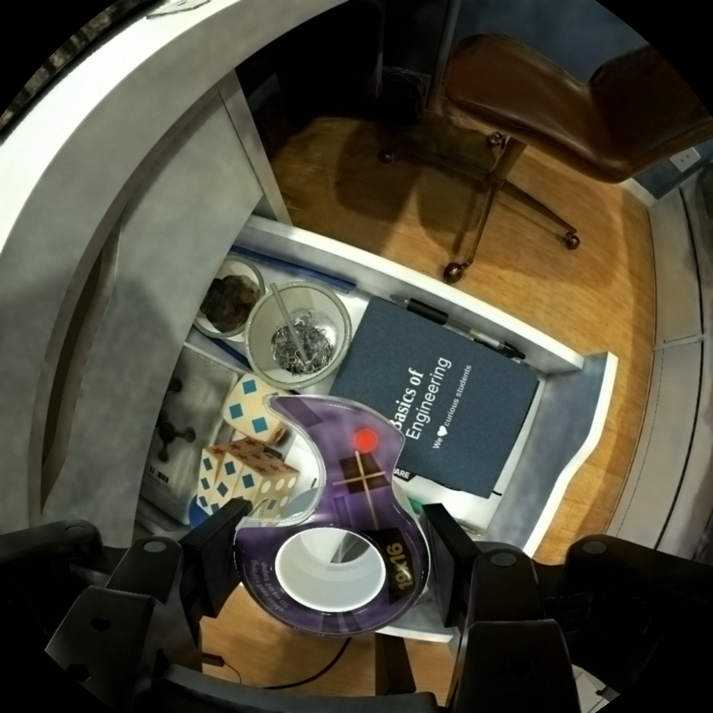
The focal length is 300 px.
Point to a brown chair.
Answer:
(554,104)

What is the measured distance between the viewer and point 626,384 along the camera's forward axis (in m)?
0.768

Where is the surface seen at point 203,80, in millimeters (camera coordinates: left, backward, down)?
(64, -73, -116)

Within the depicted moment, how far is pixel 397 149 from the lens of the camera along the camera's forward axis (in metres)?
0.784

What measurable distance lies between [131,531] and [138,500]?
0.207 feet

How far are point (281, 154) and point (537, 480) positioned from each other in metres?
1.154

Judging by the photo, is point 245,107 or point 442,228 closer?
point 245,107

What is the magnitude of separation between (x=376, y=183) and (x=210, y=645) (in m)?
1.826

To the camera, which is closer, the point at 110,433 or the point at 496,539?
the point at 110,433

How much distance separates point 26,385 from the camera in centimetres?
5.8

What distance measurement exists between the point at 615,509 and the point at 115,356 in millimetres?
1393

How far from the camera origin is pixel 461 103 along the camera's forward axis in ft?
1.159

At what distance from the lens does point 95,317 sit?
10.5 centimetres

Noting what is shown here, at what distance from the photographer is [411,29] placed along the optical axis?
0.613 meters

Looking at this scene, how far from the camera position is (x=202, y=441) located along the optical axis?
23.5 cm

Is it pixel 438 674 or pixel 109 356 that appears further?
pixel 438 674

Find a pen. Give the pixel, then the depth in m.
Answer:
(403,300), 0.252 m

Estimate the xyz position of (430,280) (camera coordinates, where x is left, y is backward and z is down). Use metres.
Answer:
(-0.060, -0.228, -0.061)

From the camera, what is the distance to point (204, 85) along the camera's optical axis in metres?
0.076

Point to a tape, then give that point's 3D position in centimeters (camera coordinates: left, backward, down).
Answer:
[345, 607], at (0.3, -6.1, 6.9)

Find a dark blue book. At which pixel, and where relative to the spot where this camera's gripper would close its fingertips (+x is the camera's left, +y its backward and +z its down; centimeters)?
(467, 448), offset (-10.6, -15.5, 2.4)
